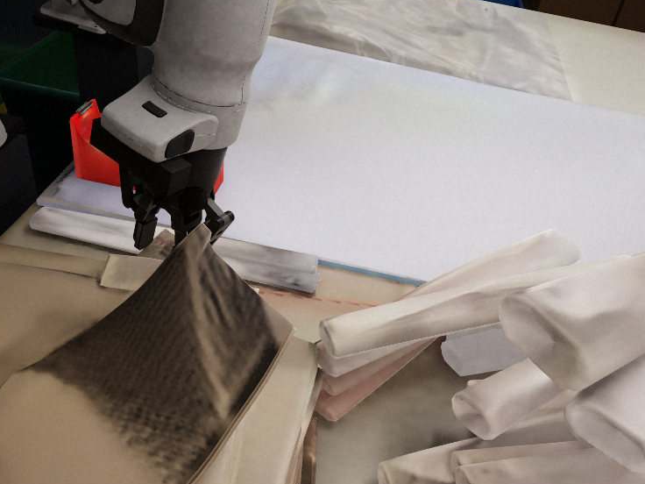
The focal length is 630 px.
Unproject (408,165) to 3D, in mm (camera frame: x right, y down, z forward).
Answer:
(148, -131, 1074)

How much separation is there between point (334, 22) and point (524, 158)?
62.8cm

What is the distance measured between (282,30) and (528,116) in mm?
588

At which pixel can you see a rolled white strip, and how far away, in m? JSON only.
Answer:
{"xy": [555, 323], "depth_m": 0.461}

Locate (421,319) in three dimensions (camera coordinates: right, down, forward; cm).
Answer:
(9.1, 7.2, 58.2)

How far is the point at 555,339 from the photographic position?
0.482 m

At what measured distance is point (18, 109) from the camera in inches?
70.65

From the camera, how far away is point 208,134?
1.852ft

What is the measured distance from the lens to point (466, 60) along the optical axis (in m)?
1.478

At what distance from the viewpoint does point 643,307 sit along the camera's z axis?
0.498 meters

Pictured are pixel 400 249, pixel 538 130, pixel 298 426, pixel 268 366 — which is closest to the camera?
pixel 268 366

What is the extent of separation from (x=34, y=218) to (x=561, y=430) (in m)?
0.683

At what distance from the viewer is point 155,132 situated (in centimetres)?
53.0

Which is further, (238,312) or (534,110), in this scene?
(534,110)

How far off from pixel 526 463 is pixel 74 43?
4.150 feet

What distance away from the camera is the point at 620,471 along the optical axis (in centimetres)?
53.4

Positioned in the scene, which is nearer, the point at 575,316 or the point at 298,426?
the point at 575,316

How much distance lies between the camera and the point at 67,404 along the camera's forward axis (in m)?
0.403
